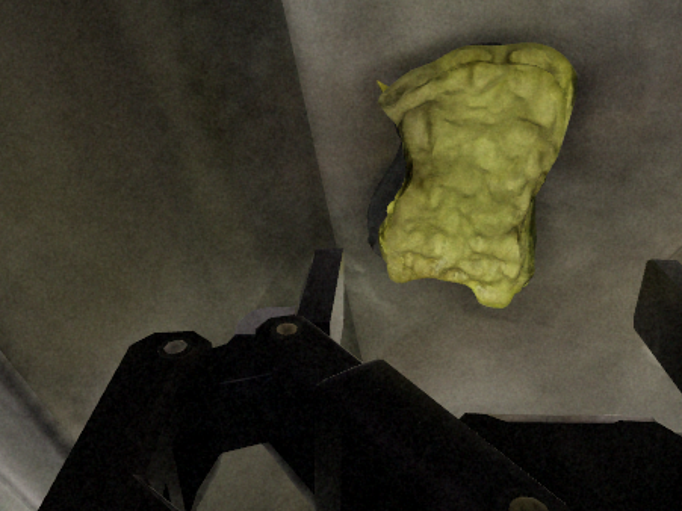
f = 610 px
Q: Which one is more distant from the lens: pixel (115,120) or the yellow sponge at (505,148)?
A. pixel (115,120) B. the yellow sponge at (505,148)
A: B. the yellow sponge at (505,148)
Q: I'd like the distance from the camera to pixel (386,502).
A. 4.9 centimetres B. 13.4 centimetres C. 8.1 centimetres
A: C. 8.1 centimetres
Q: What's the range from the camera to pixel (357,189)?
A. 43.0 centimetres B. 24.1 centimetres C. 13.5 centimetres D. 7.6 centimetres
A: B. 24.1 centimetres
